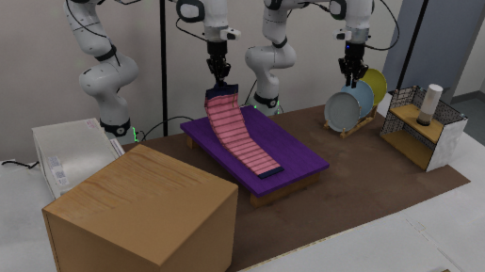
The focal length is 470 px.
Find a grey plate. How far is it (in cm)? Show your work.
Pixel: (343, 108)
Edges: (342, 92), (342, 131)
Size in the image = 131 - 92 = 39 px
Actual size ≈ 18.2 cm
Distance from the camera = focal length × actual size / size in the image = 470 × 18.2 / 39 = 219.3 cm
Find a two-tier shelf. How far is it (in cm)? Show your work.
Pixel: (425, 143)
Edges: (389, 107), (454, 149)
Size in the image = √((454 - 389)² + (149 - 107)²) = 77 px
Actual size ≈ 35.7 cm
Distance from the camera = focal length × actual size / size in the image = 470 × 35.7 / 77 = 217.9 cm
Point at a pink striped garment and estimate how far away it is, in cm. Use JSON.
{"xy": [251, 157], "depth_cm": 178.2}
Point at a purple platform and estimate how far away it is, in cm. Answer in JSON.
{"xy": [269, 139], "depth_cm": 191.5}
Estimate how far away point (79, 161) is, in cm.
146.9
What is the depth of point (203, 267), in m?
1.281
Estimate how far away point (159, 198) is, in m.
1.194
